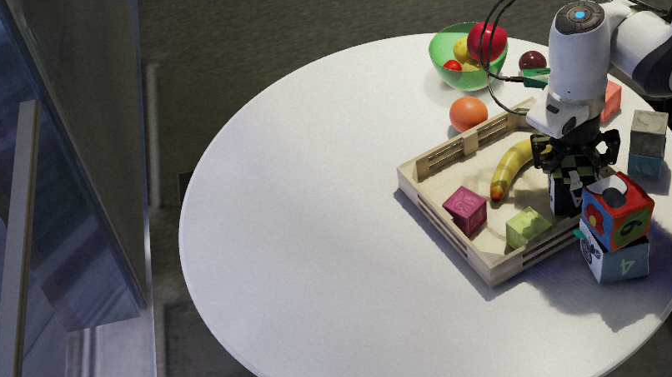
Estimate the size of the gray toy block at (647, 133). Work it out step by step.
Physical span ≈ 7.4 cm
Opposite edges: (645, 154), (651, 111)
Span in the image = √((651 − 645)² + (154 − 111)²) = 43 px
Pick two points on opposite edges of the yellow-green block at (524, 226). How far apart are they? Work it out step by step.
Physical span ≈ 7.1 cm
Opposite edges: (506, 237), (542, 216)
Span in the image = √((542 − 506)² + (237 − 216)²) = 42 px
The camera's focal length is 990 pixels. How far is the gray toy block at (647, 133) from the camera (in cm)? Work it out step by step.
Depth = focal length × physical span / span in the image = 990 × 7.4 / 43 = 170.4 cm
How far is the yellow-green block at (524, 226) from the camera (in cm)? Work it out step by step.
Depth = focal length × physical span / span in the image = 990 × 7.1 / 42 = 167.4 cm
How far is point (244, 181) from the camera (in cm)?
188.1
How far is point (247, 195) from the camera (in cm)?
185.3
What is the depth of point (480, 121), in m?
1.82
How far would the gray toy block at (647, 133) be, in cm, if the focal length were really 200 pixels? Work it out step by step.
Depth = focal length × physical span / span in the image = 200 × 7.4 / 43 = 34.4 cm
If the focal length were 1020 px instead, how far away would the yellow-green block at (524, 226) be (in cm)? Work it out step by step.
Depth = focal length × physical span / span in the image = 1020 × 7.1 / 42 = 172.4 cm
